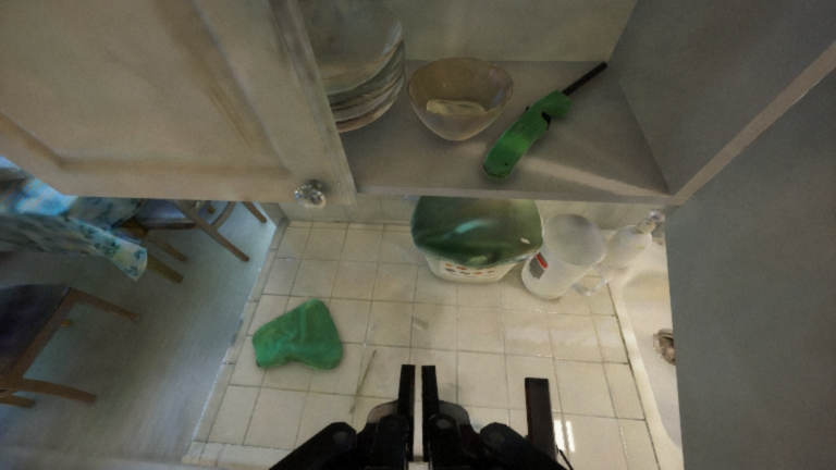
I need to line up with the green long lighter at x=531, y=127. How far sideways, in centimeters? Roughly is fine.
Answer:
Roughly 14 cm to the right for the green long lighter at x=531, y=127.
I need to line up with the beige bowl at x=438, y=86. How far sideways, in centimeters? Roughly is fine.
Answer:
Roughly 3 cm to the right for the beige bowl at x=438, y=86.
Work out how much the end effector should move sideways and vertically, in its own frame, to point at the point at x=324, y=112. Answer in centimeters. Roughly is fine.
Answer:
To center the point at x=324, y=112 on the tool axis, the gripper moves 8 cm to the left and 16 cm up.
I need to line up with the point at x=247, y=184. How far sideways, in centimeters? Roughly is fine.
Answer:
Roughly 19 cm to the left for the point at x=247, y=184.
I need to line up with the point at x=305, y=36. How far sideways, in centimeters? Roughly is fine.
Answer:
Roughly 8 cm to the left for the point at x=305, y=36.
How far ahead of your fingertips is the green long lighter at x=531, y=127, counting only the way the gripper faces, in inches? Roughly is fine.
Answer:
10 in.
